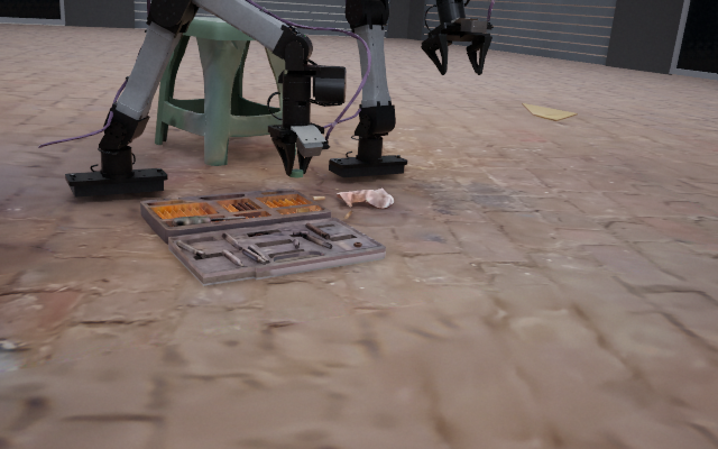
The camera sees the crumpled white cloth near (374, 196) at a depth of 1.496 m.
Going straight from pixel (668, 434) to the green-handled screwdriver near (199, 219) covers 0.838 m.
Between pixel (668, 434) and pixel (199, 246), the greater distance from the camera belongs to pixel (199, 246).
Of the two, the green-handled screwdriver near (199, 219) and pixel (507, 347), the one nearest the camera is pixel (507, 347).
Ranking pixel (315, 84) and pixel (167, 431) by depth, the farther comes out as pixel (315, 84).
Pixel (236, 308) appears at a camera distance of 0.985 m.
